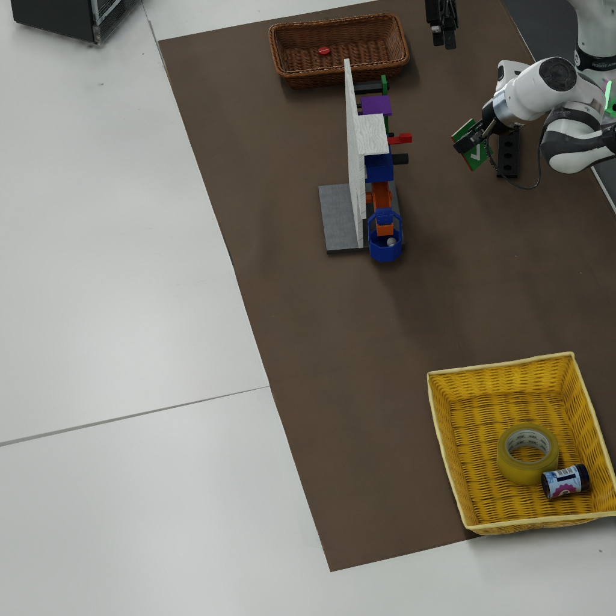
The upright grey board seen at (343, 234) is at a depth of 15.1 ft.
The yellow tape seen at (530, 474) sits 13.4 ft from the camera.
The chute seen at (382, 196) has a depth from the camera of 14.8 ft.
The bottle seen at (571, 476) lies at roughly 13.4 ft from the camera.
The blue octagonal container seen at (378, 252) appears at a camera distance of 14.8 ft.
In camera coordinates, pixel (577, 321) has a depth of 14.5 ft.
The distance from the camera to pixel (178, 234) is 15.3 ft.
